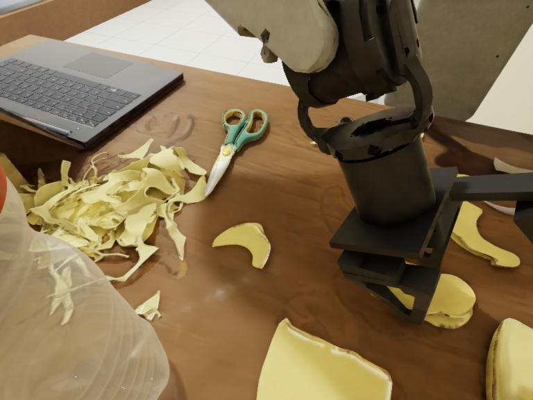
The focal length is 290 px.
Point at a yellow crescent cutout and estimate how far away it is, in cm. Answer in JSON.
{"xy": [238, 234], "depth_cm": 31.5}
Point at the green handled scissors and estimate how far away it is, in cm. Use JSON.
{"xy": [218, 172], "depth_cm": 36.9}
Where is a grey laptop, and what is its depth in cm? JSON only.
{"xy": [79, 81], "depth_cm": 49.8}
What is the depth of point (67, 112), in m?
0.435
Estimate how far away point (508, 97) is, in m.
1.193
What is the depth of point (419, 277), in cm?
19.4
